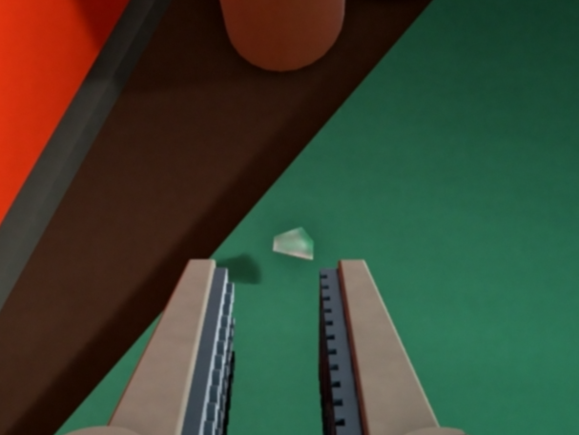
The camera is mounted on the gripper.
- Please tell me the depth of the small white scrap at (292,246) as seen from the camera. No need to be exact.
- Approximately 23cm
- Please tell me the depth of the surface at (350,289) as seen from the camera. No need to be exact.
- Approximately 13cm
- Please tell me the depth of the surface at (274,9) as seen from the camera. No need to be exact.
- Approximately 24cm
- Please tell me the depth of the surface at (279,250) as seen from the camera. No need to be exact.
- Approximately 23cm
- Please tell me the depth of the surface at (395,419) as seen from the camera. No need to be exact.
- Approximately 10cm
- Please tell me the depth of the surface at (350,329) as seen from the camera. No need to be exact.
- Approximately 12cm
